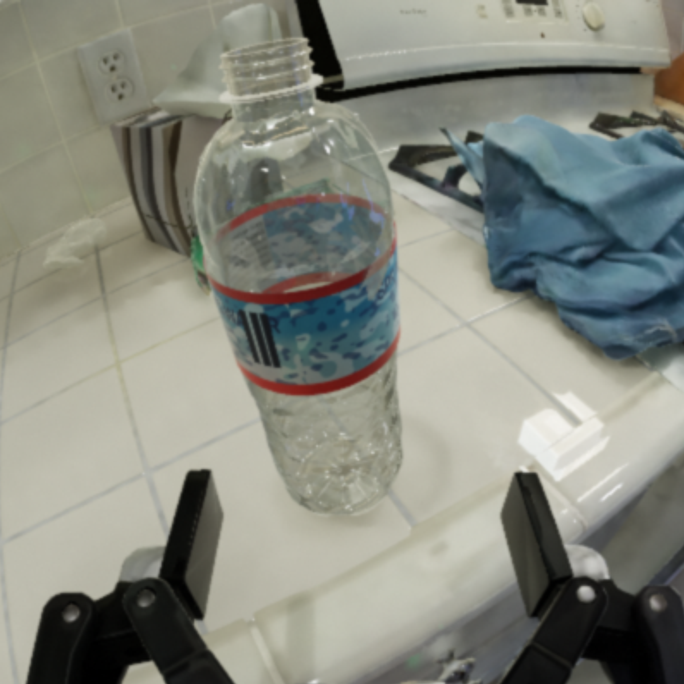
<question>Check whether the clear plastic bottle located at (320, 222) sits less than 0.11 metres away from the jaw tips.</question>
<answer>Yep.</answer>
<question>Looking at this frame, how far are the fingertips from the blue cloth located at (593, 262)?</question>
<answer>Looks like 0.263 metres.</answer>
<question>How far does the point at (660, 538) sit to either side of the jaws?</question>
<answer>About 0.246 metres right, I think.</answer>
<question>how far left-right is the point at (205, 128) relative to the hand</question>
<answer>Roughly 0.117 metres left for the point at (205, 128).</answer>
